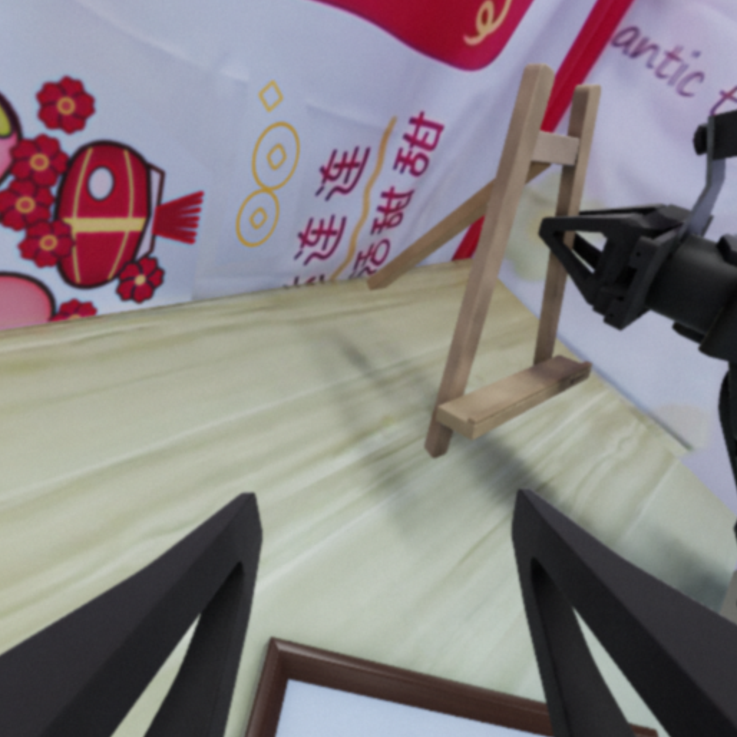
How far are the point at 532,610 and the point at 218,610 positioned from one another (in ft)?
0.206

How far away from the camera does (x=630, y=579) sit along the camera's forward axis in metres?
0.065

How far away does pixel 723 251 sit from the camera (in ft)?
0.952

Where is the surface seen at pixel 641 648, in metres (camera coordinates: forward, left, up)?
(0.055, -0.034, -0.035)

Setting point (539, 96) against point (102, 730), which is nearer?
point (102, 730)

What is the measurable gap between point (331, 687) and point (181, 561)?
28.8cm

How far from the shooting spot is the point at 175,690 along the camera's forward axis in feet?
0.279

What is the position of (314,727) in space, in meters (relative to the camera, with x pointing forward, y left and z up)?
(0.287, 0.032, -0.220)

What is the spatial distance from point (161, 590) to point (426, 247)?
1.255ft

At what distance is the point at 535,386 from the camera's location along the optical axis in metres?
0.371

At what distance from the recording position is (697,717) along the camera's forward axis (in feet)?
0.150

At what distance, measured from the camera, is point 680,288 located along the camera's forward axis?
30.2 centimetres

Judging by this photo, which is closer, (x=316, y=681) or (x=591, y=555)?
(x=591, y=555)

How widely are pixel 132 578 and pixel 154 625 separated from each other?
0.033 ft

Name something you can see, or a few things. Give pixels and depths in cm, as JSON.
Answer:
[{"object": "light wooden easel stand", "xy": [453, 415], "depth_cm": 32.9}]

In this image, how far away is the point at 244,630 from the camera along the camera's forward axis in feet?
0.322

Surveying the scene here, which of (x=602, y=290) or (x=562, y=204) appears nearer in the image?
(x=602, y=290)

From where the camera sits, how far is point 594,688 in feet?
0.266
